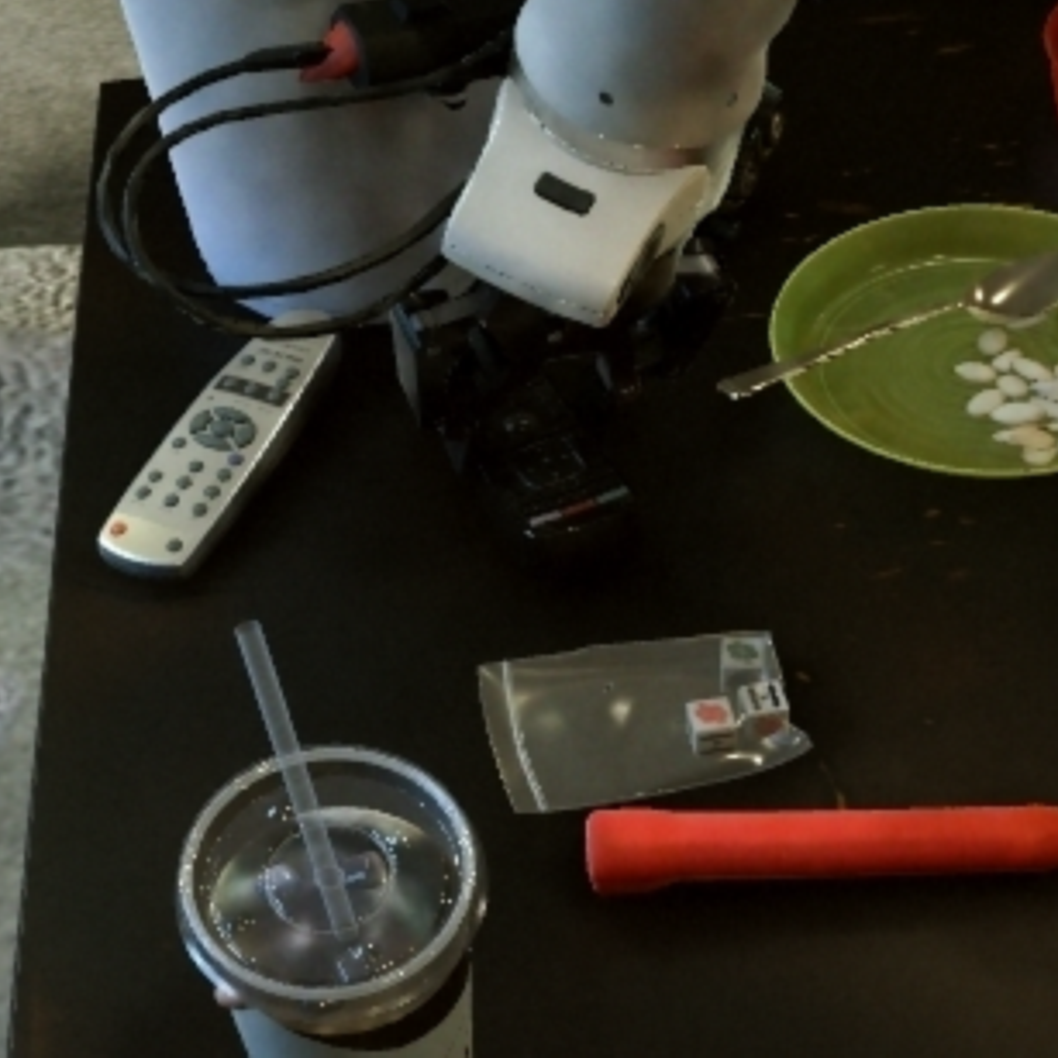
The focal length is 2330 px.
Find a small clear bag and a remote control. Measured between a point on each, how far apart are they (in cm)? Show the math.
Small clear bag: at (728, 715), depth ≈ 86.9 cm
Remote control: at (225, 453), depth ≈ 101.0 cm
Offset in the image plane ≈ 21.8 cm
Depth offset = 101.0 − 86.9 = 14.1 cm
Total distance = √(offset in the image plane² + depth offset²) = √(21.8² + 14.1²) = 26.0 cm
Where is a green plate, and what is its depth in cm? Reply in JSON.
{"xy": [877, 398], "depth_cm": 101.9}
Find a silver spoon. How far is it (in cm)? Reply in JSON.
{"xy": [1045, 287], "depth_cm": 105.2}
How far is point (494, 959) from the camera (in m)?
0.821
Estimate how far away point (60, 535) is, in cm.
101.2
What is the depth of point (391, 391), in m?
1.061
